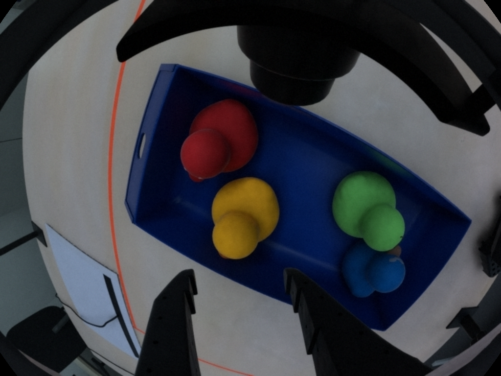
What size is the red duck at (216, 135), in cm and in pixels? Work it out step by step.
Physical size: about 4.3 cm
Edges: (207, 106), (228, 171)
Apparent size = sqrt((228 - 207)^2 + (171 - 106)^2) = 68 px
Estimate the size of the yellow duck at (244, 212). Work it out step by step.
Physical size: about 4.7 cm
Edges: (244, 177), (246, 255)
Apparent size = sqrt((246 - 244)^2 + (255 - 177)^2) = 78 px
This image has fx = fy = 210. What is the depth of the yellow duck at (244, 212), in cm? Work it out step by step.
Distance = focal length * physical size / apparent size = 210 * 4.7 / 78 = 12.7 cm
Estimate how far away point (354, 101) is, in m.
0.117
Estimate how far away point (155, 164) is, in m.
0.113
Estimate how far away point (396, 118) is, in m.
0.113
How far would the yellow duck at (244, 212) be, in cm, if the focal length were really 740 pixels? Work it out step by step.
Distance = focal length * physical size / apparent size = 740 * 4.7 / 78 = 44.6 cm
